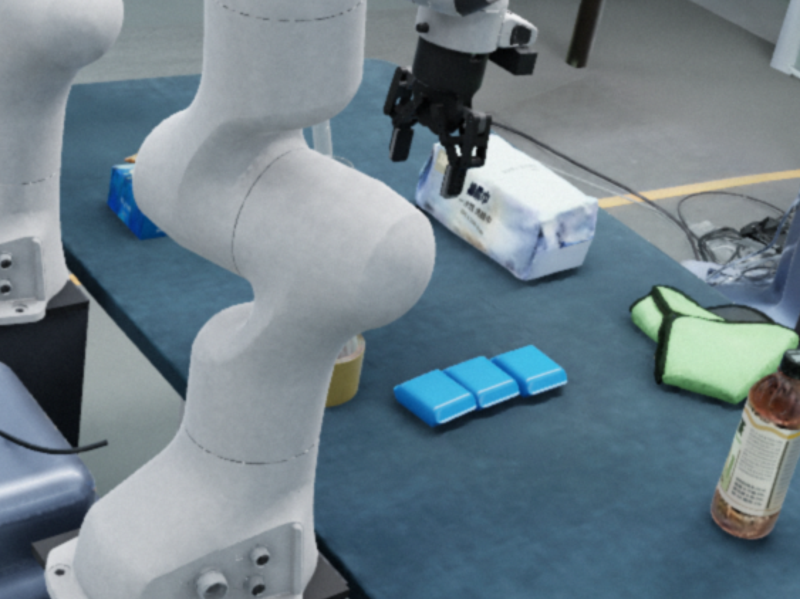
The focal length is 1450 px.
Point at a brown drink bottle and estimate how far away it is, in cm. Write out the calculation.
Location: (768, 473)
Endpoints: (732, 442), (795, 464)
Size in pixels = sqrt((795 - 732)^2 + (464 - 442)^2) = 67 px
True size: about 6.3 cm
Depth = focal length * true size / size in pixels = 1450 * 6.3 / 67 = 136.3 cm
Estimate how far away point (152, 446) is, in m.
2.53
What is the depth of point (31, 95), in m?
1.40
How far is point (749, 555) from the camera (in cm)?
139.3
